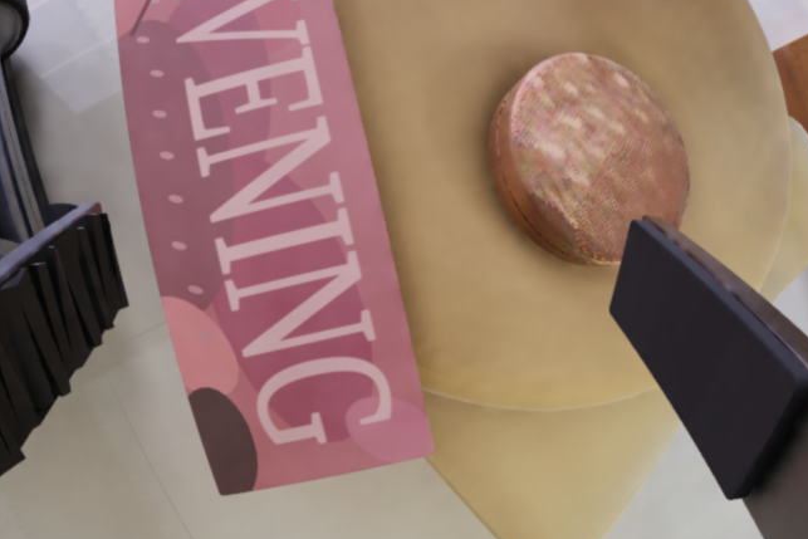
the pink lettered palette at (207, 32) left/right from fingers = 0.048 m to the left
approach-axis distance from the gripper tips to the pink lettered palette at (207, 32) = 0.070 m
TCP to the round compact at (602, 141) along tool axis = 0.072 m
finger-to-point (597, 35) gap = 0.158 m
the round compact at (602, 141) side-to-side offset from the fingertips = 0.071 m to the right
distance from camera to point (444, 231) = 0.154 m
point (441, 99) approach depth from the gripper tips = 0.093 m
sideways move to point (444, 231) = 0.022 m to the right
